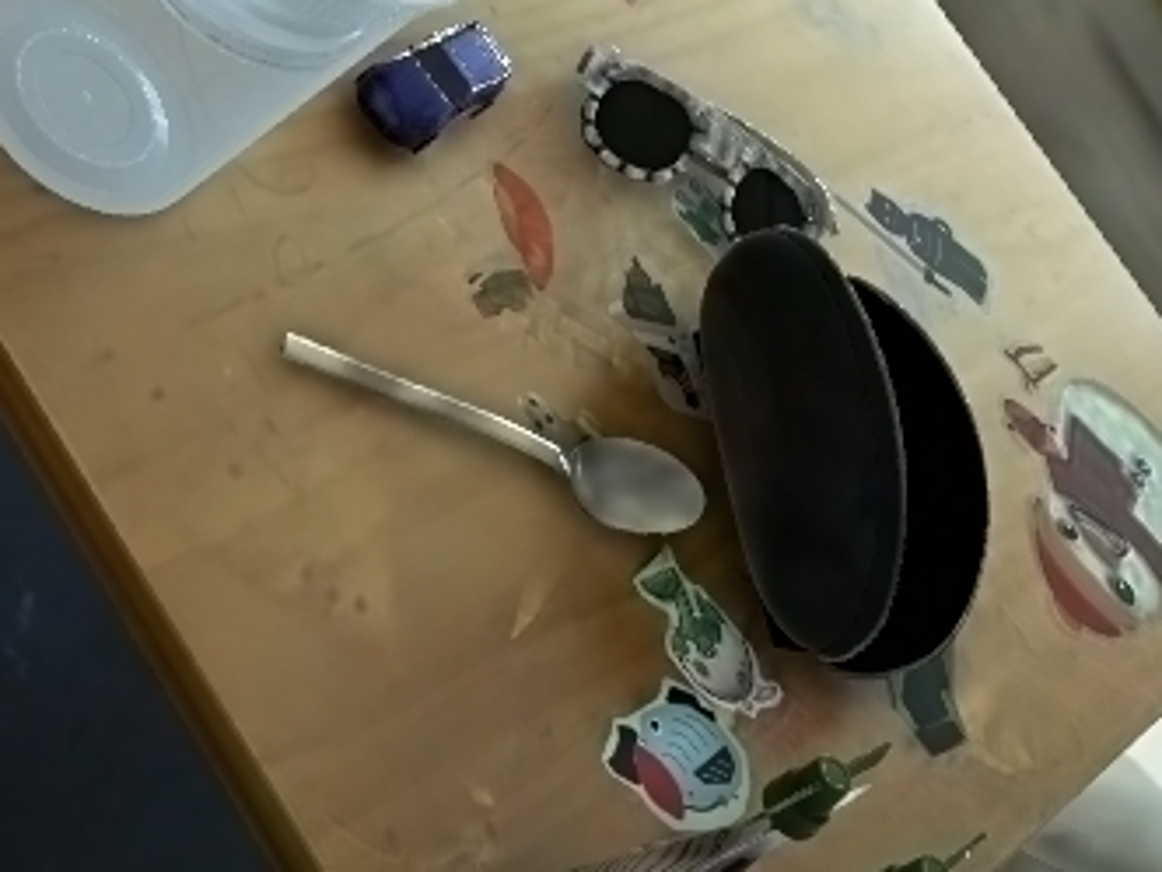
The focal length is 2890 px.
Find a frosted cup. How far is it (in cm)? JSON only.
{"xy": [110, 85], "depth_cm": 84.7}
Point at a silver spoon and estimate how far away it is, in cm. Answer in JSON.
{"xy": [642, 474], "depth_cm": 97.4}
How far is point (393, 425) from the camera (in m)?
0.922
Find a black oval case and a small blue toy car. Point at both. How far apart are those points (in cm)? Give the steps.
Black oval case: at (827, 439), depth ≈ 95.3 cm
Small blue toy car: at (404, 99), depth ≈ 99.7 cm
Offset in the image plane ≈ 17.9 cm
Depth offset = 99.7 - 95.3 = 4.4 cm
Straight-line distance = √(offset in the image plane² + depth offset²) = √(17.9² + 4.4²) = 18.4 cm
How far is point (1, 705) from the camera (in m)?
1.442
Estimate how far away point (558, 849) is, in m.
0.860
